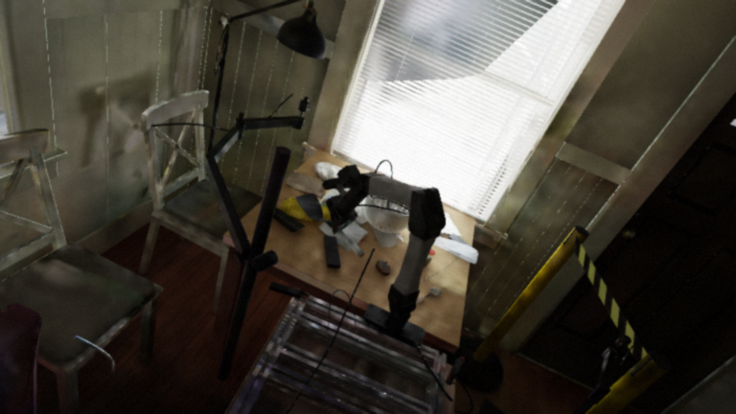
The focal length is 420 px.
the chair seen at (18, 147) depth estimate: 1.32 m
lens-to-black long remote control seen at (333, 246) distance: 1.60 m
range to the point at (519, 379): 2.38 m
